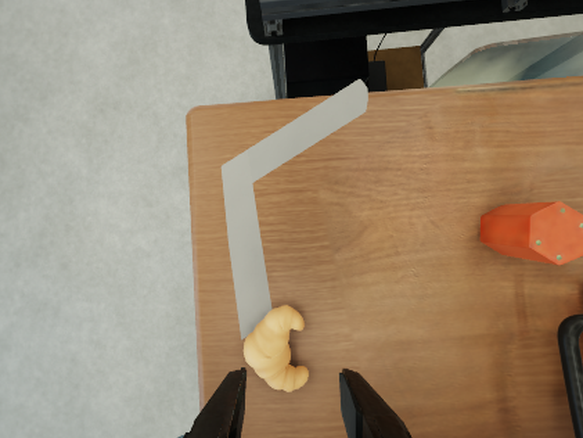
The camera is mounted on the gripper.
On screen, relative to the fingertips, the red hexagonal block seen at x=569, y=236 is higher.
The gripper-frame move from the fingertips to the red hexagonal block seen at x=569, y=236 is 18.7 cm to the right, 8.8 cm up and 0.9 cm forward.
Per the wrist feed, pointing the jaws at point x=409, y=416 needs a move down.
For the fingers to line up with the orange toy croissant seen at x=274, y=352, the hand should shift 1.3 cm to the left.
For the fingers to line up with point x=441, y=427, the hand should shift 12.6 cm to the right.
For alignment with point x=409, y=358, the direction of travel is right.
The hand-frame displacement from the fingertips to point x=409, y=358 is 10.1 cm to the right, 1.6 cm down and 6.0 cm forward.
